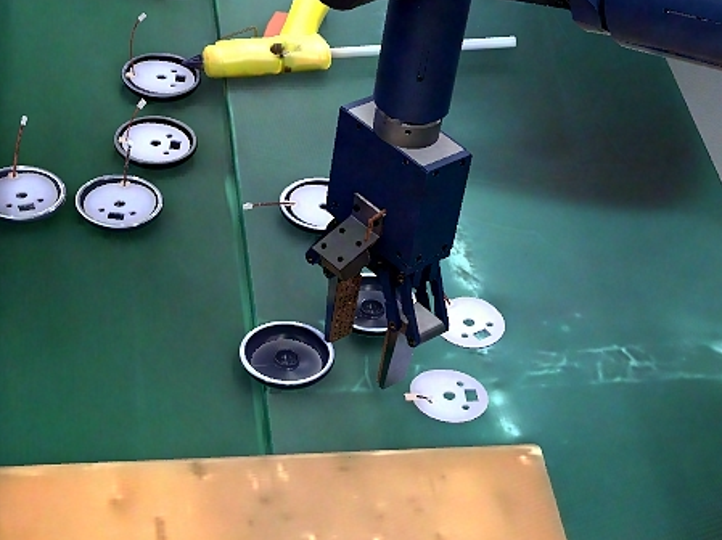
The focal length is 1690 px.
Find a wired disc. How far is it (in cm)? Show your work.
Position in the image: (430, 397)
Opposite edges: (414, 379), (482, 413)
Apparent size = sqrt((482 - 414)^2 + (413 - 379)^2) = 76 px
Actual size ≈ 5.6 cm
Distance from the camera = focal length * actual size / apparent size = 1690 * 5.6 / 76 = 124.5 cm
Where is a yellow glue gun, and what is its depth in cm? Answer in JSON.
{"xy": [311, 12], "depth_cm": 149.9}
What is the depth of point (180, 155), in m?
1.370
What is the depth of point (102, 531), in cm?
106.3
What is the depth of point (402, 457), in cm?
114.4
